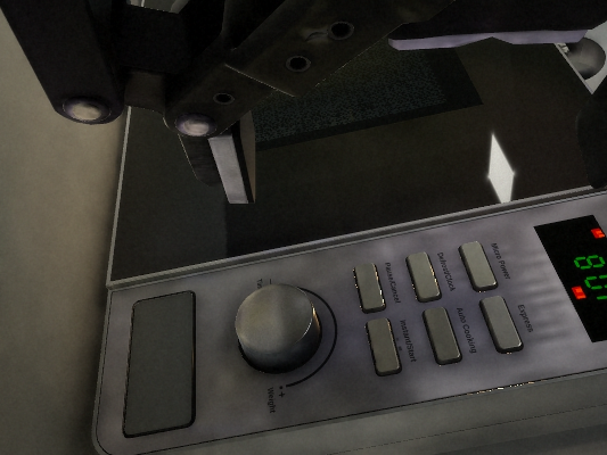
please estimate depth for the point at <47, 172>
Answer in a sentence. The camera is 24.9 cm from the point at <47, 172>.
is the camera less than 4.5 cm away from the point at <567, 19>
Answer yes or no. No.
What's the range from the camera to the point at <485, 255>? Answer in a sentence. It's roughly 24.1 cm from the lens.
